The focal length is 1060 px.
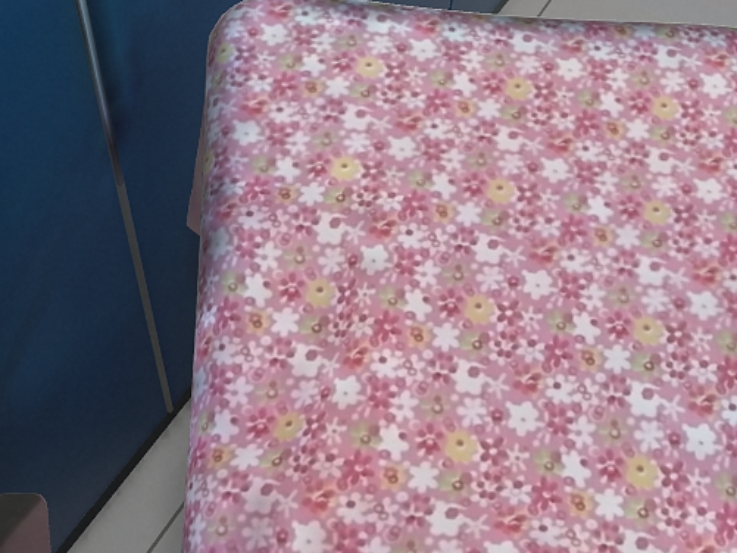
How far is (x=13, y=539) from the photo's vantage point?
0.09 meters

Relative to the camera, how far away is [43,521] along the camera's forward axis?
0.336 ft

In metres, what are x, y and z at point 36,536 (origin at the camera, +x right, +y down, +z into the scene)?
(-0.031, 0.024, 0.100)

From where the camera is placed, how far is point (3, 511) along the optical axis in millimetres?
97

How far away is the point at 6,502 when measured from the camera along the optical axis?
0.325 ft

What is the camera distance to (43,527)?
102 mm

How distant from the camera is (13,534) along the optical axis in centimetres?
9.3

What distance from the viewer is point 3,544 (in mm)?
90

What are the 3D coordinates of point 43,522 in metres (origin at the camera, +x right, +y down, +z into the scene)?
(-0.031, 0.024, 0.102)

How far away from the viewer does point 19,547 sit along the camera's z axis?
3.73 inches

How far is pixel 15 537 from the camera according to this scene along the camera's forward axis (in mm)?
93
